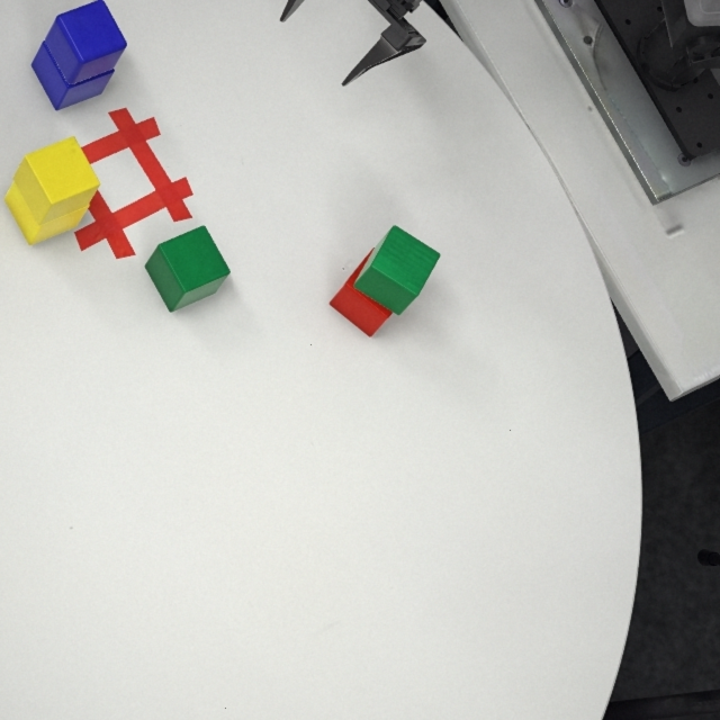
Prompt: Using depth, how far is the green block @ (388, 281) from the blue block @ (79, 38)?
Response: 34cm

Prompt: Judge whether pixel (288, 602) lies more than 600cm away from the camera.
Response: nope

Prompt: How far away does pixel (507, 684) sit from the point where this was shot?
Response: 247cm

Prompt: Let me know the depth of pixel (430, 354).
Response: 256cm

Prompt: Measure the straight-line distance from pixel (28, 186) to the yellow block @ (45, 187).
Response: 3cm

